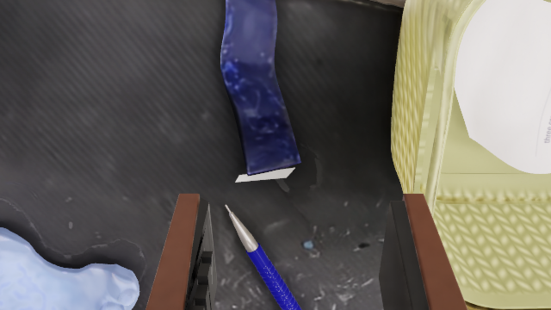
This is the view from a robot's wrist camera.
Would the blue articulating paper strip at <243, 49> remain out ahead of the end effector after it moves 87 millimetres forward?
yes

How far left/right must the TCP travel to sit in line with the blue articulating paper strip at <243, 49>?
Should be 18 millimetres to the left.

How far is the spot at pixel <110, 10> from the end effector fingertips?
143 millimetres, roughly.

left or right of the jaws: the spot at pixel <2, 8>
Left, that's it.

Does the end effector have to travel left to line up with the spot at pixel <92, 131>?
yes

Camera distance of the spot at pixel <92, 131>?
Approximately 268 millimetres.

